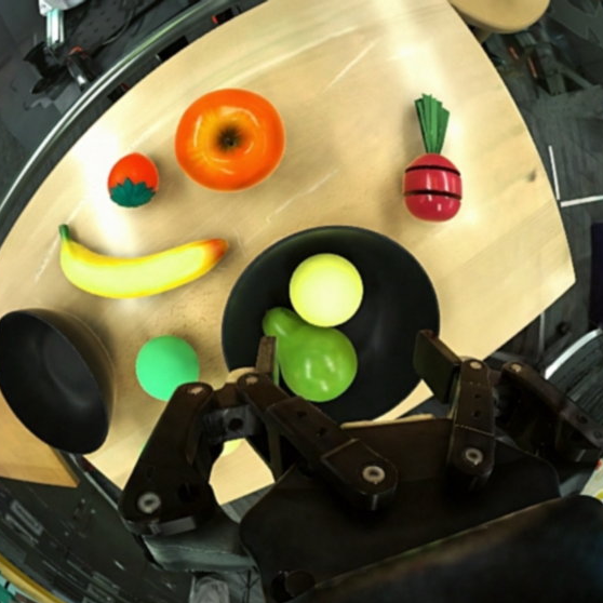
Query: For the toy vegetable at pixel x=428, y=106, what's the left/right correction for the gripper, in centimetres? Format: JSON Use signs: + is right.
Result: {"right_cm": 9.5}
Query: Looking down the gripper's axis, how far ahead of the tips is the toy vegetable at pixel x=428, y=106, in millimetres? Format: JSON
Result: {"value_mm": 110}
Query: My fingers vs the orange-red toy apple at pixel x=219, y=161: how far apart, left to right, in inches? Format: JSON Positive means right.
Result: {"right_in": -2.7}
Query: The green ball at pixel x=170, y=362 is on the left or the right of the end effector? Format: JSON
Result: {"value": "left"}
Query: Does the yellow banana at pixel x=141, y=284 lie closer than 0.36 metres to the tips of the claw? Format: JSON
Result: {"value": true}
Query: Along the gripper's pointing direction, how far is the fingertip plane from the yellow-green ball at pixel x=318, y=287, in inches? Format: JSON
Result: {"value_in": 2.7}
